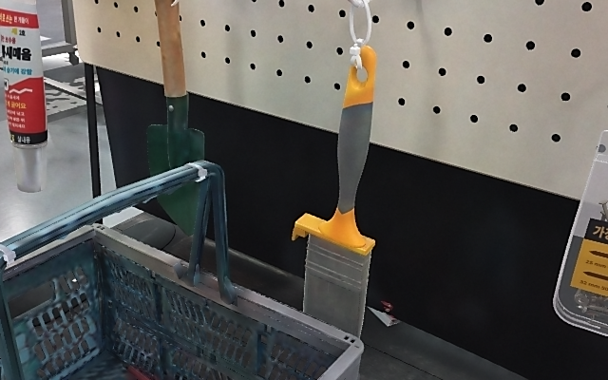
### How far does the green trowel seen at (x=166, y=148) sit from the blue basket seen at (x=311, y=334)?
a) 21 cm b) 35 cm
a) 21 cm

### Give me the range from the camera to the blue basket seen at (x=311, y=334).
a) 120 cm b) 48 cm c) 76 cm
b) 48 cm

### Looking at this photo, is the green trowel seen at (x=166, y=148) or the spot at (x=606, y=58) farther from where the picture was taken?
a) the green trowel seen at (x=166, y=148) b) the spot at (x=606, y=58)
a) the green trowel seen at (x=166, y=148)

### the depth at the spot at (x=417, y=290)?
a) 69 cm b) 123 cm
a) 69 cm

